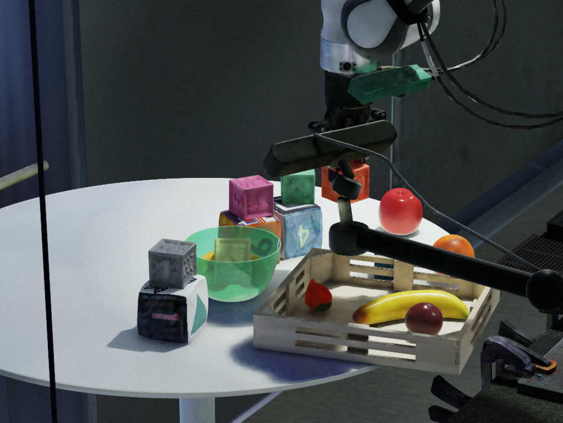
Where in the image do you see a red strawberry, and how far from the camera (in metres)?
(314, 294), 2.402 metres

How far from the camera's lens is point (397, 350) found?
7.342ft

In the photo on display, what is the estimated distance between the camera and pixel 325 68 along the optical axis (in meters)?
2.407

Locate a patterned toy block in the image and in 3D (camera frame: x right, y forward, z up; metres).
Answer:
(185, 308), at (-0.136, 2.298, -0.138)

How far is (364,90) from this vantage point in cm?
233.3

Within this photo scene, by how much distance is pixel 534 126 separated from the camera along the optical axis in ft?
7.252

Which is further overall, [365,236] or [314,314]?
[314,314]

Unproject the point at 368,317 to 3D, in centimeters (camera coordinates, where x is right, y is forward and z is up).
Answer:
(12.7, 236.0, -15.4)

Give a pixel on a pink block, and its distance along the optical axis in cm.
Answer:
[255, 201], 257.9 cm

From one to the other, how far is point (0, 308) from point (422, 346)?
65.7 centimetres

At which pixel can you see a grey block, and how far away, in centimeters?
(165, 272), 231.1 centimeters

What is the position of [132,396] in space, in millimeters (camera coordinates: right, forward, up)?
(-200, 2179, -248)

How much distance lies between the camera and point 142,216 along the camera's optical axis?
111.49 inches

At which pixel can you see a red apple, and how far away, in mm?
[395,218], 2714 mm

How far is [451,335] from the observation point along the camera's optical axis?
2226 millimetres

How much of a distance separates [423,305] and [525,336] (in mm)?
292

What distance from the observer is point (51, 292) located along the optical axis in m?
2.505

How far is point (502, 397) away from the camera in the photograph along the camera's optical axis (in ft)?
7.395

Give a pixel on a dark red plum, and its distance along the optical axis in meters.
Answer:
(431, 320), 2.316 meters

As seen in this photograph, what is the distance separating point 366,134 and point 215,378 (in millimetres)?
492

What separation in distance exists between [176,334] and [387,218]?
545mm

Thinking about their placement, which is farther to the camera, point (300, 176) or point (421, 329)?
point (300, 176)

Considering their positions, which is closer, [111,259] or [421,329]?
[421,329]
